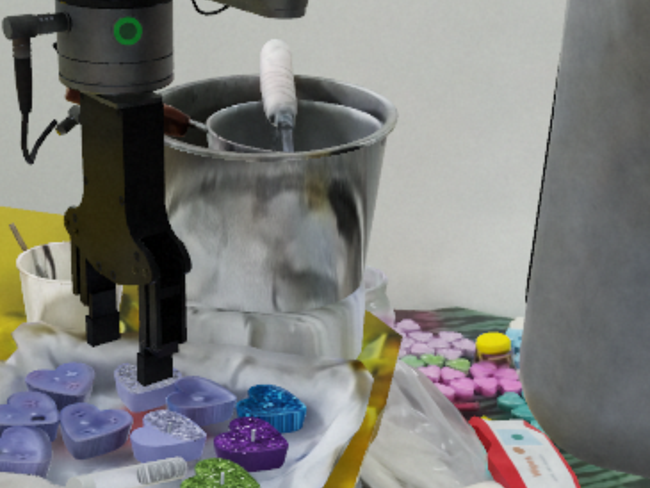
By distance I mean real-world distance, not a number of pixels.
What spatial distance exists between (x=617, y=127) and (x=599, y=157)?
0.64 inches

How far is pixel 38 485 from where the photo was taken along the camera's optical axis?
545mm

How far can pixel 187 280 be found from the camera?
69.1cm

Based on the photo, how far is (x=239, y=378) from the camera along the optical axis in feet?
2.201

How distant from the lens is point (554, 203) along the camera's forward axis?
422 millimetres

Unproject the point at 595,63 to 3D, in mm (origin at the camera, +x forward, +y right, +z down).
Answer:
(383, 87, -58)

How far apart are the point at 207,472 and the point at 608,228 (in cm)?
26.2

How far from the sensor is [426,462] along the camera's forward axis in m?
1.357

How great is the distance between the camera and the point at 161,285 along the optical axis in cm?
61.1

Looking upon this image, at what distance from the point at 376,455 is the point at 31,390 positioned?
70.6 centimetres

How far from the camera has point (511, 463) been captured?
4.664 feet

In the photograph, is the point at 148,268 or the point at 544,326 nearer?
the point at 544,326

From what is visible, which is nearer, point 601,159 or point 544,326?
point 601,159

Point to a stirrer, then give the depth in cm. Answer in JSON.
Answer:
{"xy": [271, 63], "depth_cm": 76.6}

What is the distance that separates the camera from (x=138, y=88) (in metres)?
0.570

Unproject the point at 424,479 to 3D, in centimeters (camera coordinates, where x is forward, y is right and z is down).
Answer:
(133.2, 11.1, 26.4)

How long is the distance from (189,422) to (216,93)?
0.239 meters

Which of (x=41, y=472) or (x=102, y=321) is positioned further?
(x=102, y=321)
